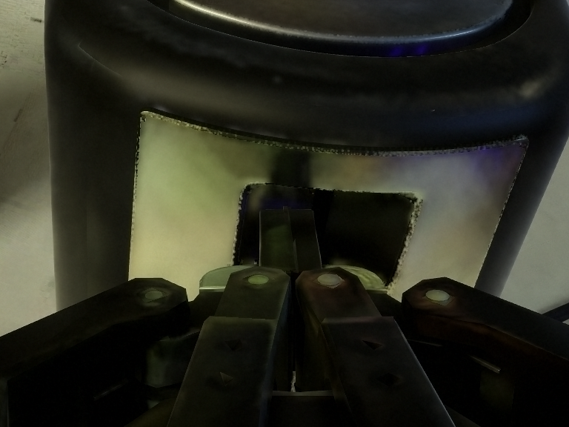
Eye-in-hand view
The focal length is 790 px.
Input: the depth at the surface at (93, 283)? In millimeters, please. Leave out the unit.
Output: 217
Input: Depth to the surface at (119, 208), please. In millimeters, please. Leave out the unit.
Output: 193
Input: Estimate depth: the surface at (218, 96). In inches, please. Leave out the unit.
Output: 6.7
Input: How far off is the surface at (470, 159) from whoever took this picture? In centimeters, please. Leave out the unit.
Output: 17.9
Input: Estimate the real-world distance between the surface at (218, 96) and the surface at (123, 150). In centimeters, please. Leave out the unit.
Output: 2.7
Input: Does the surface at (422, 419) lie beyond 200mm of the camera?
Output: no
